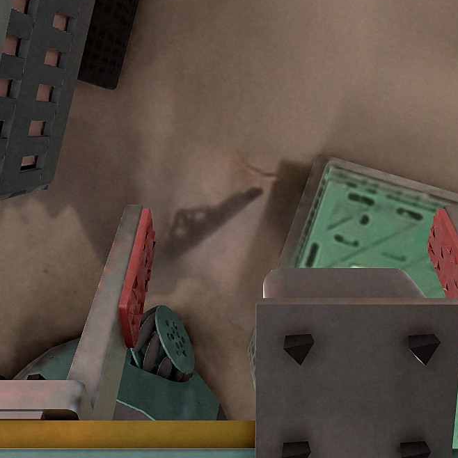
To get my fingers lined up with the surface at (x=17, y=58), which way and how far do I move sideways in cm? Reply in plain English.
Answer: The lateral move that lines the hand up with the surface at (x=17, y=58) is 15.7 centimetres to the left.
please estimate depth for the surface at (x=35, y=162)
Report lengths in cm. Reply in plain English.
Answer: The surface at (x=35, y=162) sits 42.3 centimetres from the camera.
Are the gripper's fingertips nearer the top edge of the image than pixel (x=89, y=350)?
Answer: Yes.
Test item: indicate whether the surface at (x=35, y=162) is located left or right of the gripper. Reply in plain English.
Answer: With respect to the fingers, the surface at (x=35, y=162) is located on the left.
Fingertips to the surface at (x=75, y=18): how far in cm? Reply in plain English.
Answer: The distance from the fingertips to the surface at (x=75, y=18) is 30.5 centimetres.
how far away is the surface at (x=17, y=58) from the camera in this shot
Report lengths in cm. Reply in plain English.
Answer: The distance between the lens and the surface at (x=17, y=58) is 33.1 centimetres.
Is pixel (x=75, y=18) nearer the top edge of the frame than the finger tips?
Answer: Yes.
